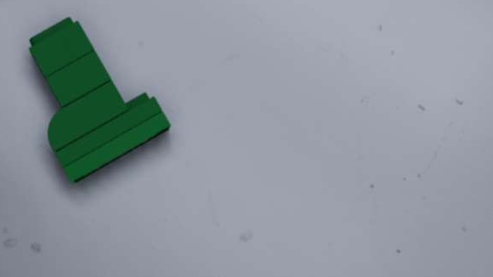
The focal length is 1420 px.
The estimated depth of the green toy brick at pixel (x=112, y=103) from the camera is 0.793 meters.
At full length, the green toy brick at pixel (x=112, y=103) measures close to 0.046 meters.
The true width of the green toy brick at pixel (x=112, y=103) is 0.020 meters.
